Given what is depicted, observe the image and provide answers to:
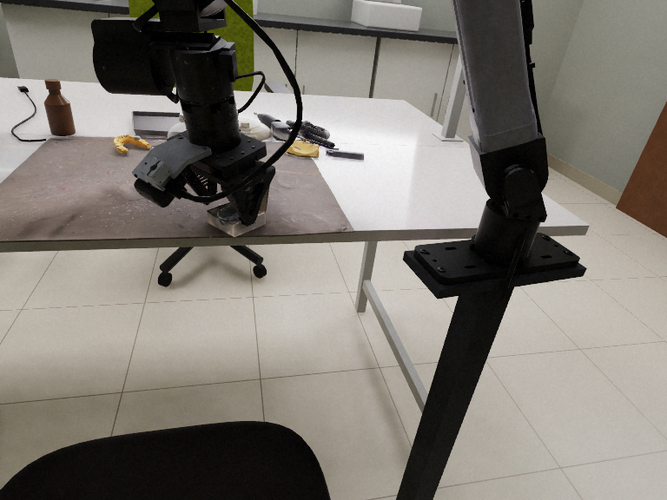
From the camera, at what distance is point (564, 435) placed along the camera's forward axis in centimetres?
128.5

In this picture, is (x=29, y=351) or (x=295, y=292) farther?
(x=295, y=292)

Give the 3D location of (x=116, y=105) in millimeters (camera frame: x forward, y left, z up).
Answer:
(995, 492, 328)

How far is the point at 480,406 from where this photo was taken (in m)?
1.345

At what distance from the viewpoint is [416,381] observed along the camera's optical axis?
1.200 meters

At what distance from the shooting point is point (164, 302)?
5.293 ft

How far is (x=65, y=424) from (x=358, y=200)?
1032mm

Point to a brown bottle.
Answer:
(62, 121)

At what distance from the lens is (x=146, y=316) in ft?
5.052

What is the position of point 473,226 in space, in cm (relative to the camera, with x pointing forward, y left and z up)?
(64.2, -20.5, 3.4)

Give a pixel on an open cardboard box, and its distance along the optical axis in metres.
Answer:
(236,228), 0.538 metres

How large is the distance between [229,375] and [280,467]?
774 mm

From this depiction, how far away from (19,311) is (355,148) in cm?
133.5

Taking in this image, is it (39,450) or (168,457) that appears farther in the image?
(39,450)

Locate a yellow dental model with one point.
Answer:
(142, 143)

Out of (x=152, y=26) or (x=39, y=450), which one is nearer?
(x=152, y=26)

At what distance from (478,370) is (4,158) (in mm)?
779

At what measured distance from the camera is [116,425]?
3.827 ft

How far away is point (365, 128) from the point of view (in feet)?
3.418

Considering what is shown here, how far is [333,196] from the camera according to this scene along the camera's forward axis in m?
0.679
